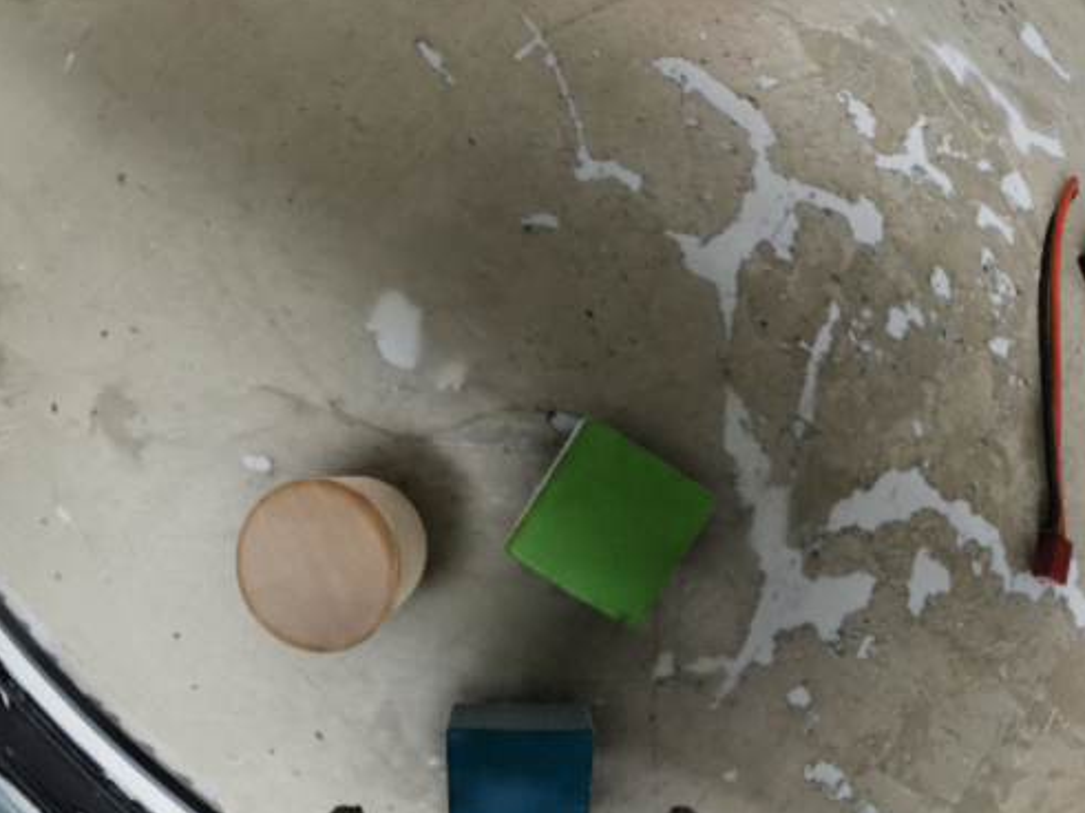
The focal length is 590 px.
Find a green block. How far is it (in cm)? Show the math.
Pixel: (604, 509)
Endpoints: (566, 591), (652, 455)
Span in pixels = √((652 − 566)² + (591 − 455)²) = 161 px
True span ≈ 2.9 cm
Distance = focal length × true span / span in pixels = 590 × 2.9 / 161 = 10.6 cm
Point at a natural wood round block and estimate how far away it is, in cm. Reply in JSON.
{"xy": [343, 548], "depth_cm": 9.0}
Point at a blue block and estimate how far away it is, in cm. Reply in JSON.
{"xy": [491, 763], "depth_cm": 10.6}
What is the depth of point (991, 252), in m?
0.120
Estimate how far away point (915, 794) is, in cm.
12.3
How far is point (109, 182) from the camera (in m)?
0.117
